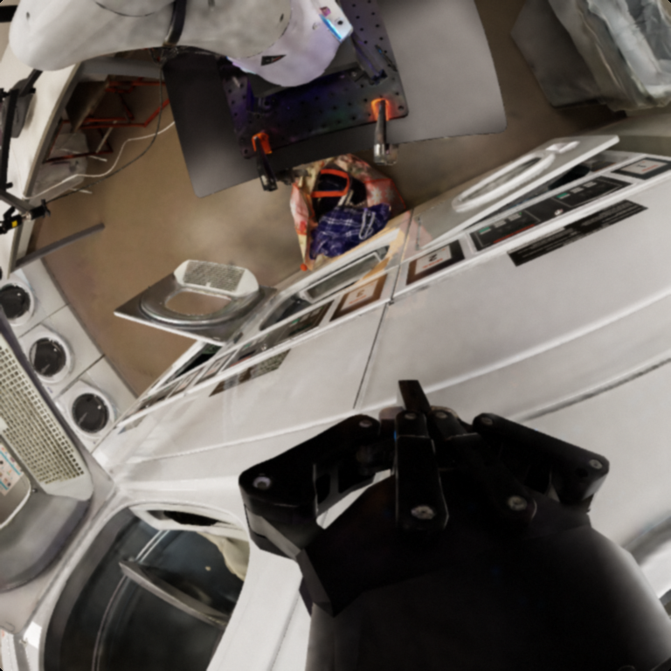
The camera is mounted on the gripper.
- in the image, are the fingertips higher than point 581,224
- No.
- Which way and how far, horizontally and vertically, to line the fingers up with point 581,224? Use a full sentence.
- The sideways and vertical offset from the gripper's axis to point 581,224 is 31.3 cm right and 14.0 cm up.
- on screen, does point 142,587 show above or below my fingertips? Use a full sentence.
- In the camera image, point 142,587 is below the fingertips.
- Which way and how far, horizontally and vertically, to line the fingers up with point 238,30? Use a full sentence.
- The sideways and vertical offset from the gripper's axis to point 238,30 is 13.3 cm left and 30.1 cm up.
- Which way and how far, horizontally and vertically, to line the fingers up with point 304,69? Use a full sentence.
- The sideways and vertical offset from the gripper's axis to point 304,69 is 9.2 cm left and 34.3 cm up.
